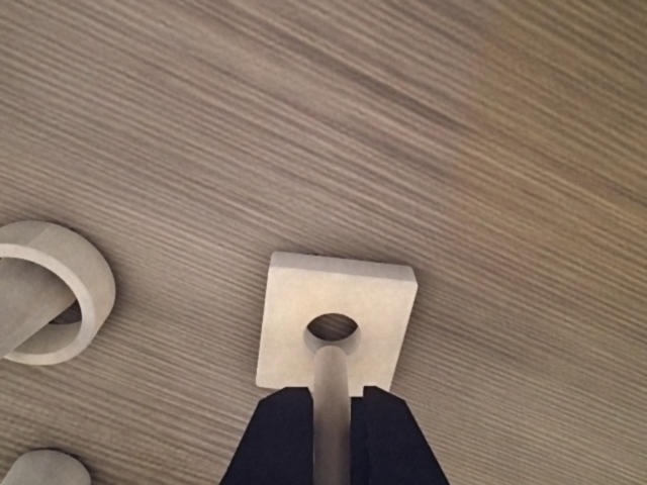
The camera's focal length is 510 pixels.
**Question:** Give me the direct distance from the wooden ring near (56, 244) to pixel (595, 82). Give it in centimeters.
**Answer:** around 15.1 centimeters

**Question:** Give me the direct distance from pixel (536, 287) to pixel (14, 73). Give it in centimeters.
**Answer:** around 16.0 centimeters

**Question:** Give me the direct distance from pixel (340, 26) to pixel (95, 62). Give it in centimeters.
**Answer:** around 6.3 centimeters

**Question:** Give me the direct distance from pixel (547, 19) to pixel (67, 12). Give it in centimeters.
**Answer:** around 11.8 centimeters

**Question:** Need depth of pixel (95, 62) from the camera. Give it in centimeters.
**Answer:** around 13.0 centimeters

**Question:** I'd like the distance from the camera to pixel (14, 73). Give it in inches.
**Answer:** around 5.2 inches

